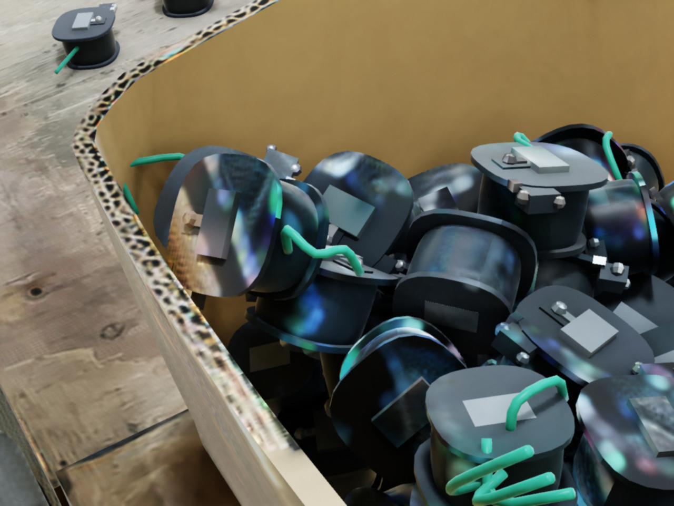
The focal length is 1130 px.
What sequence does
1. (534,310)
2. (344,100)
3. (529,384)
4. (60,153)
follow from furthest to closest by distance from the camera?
(60,153)
(344,100)
(534,310)
(529,384)

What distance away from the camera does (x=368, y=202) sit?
12.24 inches

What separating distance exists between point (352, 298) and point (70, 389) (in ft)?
0.689

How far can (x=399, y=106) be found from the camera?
0.379 meters

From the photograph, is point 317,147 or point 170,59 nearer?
point 170,59

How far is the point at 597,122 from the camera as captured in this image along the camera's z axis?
0.429 meters

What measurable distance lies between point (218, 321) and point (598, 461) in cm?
16.8

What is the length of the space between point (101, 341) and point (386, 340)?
23.6cm

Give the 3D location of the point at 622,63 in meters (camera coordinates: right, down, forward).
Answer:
(0.106, -0.070, 0.420)

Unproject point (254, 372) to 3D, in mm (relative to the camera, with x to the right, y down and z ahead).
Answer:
(-27, 39, 370)

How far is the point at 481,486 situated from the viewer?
236 millimetres

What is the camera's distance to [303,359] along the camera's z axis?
0.366 metres

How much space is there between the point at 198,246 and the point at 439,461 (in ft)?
0.255

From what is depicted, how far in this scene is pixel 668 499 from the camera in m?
0.248

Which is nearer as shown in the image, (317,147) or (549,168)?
(549,168)

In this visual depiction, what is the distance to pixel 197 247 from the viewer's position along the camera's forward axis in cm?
27.5

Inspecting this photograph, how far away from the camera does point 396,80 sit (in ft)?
1.224

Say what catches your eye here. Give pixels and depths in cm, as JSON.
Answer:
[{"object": "coil component", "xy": [558, 206], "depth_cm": 29.0}, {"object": "black component", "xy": [81, 48], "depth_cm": 63.8}]
